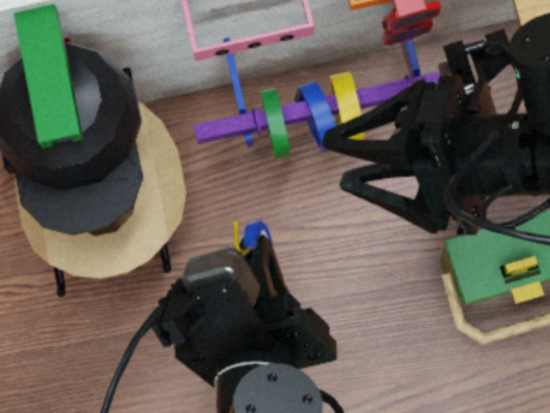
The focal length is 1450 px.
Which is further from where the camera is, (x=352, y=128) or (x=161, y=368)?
(x=161, y=368)

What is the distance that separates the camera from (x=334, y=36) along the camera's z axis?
51.82 inches

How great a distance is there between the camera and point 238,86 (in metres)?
1.251

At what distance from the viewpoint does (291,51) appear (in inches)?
52.42

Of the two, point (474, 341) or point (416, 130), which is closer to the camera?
point (416, 130)

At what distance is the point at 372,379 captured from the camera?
130.8cm

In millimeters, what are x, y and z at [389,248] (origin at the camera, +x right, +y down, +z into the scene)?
(106, 39, 1335)

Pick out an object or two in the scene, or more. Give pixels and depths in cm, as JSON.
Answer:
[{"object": "bar", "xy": [232, 125], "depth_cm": 124.5}, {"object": "green bangle", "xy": [277, 113], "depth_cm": 124.1}, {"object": "green box", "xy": [522, 273], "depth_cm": 125.3}, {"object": "blue octagonal tag", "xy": [252, 235], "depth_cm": 107.9}]

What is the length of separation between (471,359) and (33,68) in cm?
48.2

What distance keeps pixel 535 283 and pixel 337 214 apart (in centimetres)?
20.3

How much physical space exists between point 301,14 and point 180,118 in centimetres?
18.8

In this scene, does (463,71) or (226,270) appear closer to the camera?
(226,270)

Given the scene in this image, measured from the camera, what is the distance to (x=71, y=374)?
1.323 metres

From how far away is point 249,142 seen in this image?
1.248 metres

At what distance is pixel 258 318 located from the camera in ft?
3.211

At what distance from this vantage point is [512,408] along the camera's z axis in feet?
4.252

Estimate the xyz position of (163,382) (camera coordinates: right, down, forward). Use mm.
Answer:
(-102, 160, 1317)

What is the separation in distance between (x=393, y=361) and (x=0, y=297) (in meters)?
0.367
